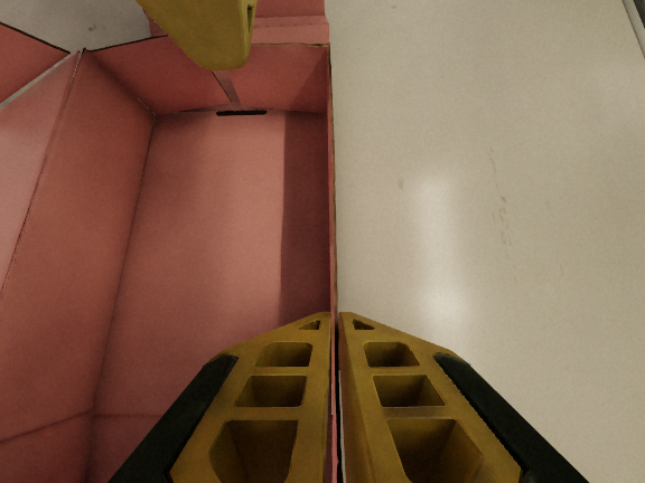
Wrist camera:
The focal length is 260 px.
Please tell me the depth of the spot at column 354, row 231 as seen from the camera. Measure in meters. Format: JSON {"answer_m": 0.136}
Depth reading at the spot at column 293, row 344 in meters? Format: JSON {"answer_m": 0.063}
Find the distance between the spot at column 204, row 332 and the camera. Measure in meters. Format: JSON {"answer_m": 0.112}
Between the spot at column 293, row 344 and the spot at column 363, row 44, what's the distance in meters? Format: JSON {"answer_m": 0.191}
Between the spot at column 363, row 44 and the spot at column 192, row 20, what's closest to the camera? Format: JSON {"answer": "spot at column 192, row 20"}
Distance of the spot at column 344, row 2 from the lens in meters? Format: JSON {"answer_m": 0.178}
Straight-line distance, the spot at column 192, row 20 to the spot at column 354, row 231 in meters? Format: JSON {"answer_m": 0.101}
